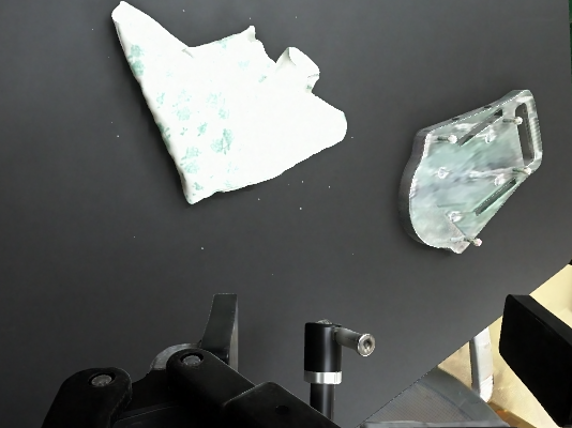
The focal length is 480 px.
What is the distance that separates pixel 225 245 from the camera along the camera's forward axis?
1.678 feet

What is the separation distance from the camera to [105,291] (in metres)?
0.454

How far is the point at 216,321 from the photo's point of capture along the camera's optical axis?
0.132 meters

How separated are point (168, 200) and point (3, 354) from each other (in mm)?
196

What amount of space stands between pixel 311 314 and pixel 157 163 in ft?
0.867

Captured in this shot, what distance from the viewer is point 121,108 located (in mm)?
433

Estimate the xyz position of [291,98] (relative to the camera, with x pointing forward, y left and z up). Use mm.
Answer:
(469, -6, 112)

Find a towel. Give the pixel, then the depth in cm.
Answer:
(216, 101), 43.3 cm

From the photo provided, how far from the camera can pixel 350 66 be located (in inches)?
21.83

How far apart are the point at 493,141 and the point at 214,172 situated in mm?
429

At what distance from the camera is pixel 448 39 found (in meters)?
0.626

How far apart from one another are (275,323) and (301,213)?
0.133 metres

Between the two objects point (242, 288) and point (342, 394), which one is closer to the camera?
point (242, 288)

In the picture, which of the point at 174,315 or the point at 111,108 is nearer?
the point at 111,108

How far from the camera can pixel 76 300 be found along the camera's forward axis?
17.39 inches

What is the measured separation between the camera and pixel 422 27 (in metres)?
0.600

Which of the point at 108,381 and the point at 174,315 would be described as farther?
the point at 174,315

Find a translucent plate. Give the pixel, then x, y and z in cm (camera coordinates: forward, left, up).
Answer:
(472, 159), at (66.2, -25.6, 7.4)

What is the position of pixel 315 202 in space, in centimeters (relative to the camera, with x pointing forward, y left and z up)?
(56.3, -3.4, 1.3)
